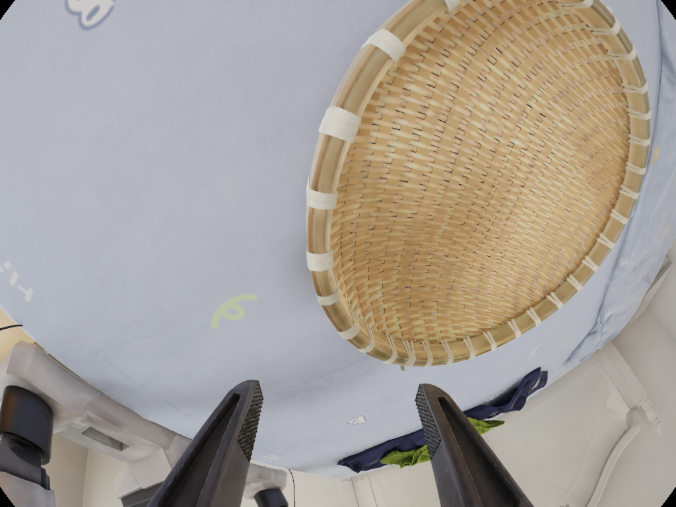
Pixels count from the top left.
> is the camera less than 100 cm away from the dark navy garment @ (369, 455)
yes
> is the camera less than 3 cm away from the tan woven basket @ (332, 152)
no
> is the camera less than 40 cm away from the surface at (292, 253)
yes
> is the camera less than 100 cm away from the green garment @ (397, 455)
yes
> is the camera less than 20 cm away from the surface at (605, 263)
no
